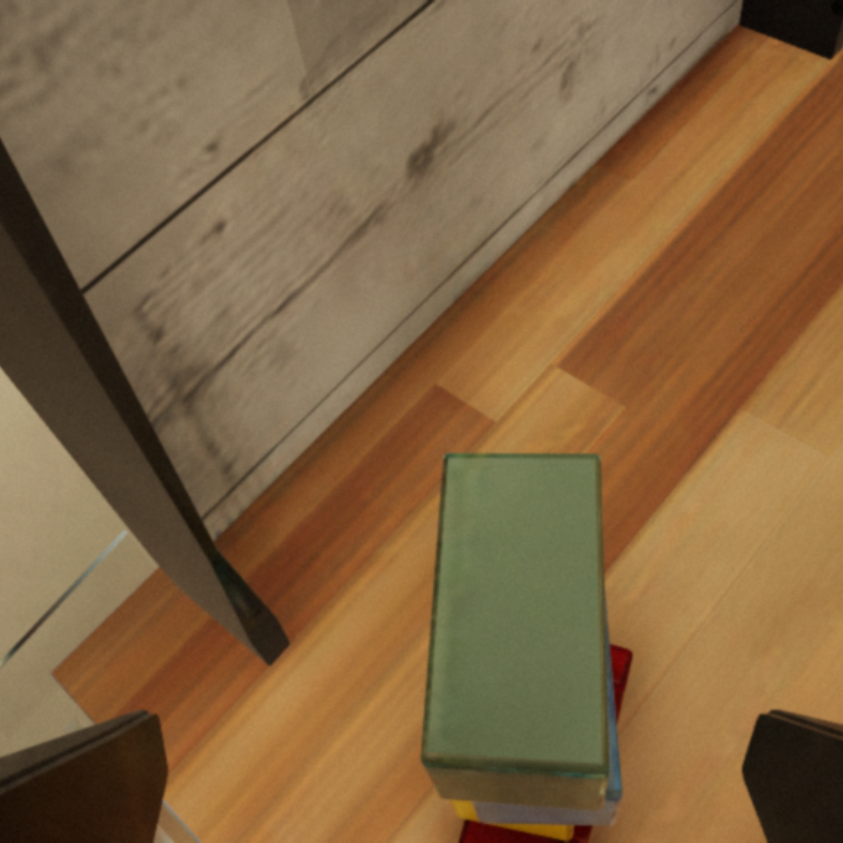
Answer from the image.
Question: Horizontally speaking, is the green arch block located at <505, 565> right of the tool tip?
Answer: yes

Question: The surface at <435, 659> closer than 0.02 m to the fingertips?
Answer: no

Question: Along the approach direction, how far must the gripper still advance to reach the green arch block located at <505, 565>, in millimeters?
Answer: 52 mm

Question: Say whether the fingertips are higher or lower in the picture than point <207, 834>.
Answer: higher

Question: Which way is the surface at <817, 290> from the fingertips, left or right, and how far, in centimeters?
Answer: 14.5 cm right

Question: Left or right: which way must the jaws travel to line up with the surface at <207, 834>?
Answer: left

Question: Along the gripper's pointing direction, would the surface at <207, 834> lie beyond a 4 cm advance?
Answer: yes

